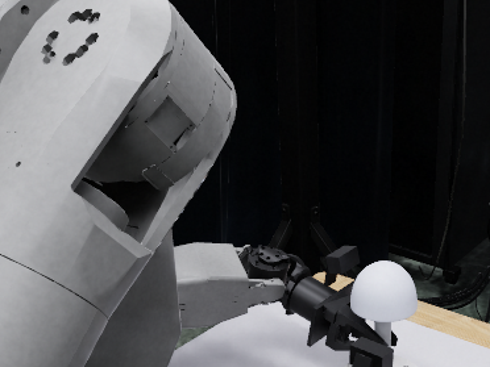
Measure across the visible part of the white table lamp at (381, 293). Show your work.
Real span ≈ 8.3 cm
Endpoints: (360, 272), (406, 318)
Span in pixels = √((406 - 360)² + (318 - 272)²) = 65 px
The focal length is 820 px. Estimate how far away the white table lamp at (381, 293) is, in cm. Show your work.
Depth = focal length · real span / span in pixels = 820 · 8.3 / 65 = 104.7 cm
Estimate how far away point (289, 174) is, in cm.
236.4
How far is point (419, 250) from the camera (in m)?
2.709
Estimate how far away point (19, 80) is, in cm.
50.1
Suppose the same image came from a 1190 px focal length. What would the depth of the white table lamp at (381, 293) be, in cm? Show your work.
Depth = focal length · real span / span in pixels = 1190 · 8.3 / 65 = 152.0 cm
